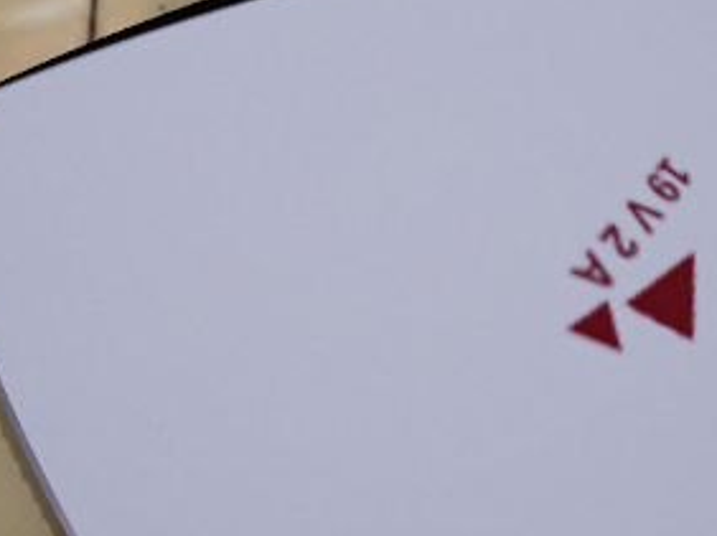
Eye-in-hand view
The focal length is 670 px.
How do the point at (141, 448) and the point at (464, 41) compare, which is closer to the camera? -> the point at (141, 448)
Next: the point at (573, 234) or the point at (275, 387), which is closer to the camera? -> the point at (275, 387)
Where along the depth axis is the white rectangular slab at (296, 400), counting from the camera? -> 113 mm
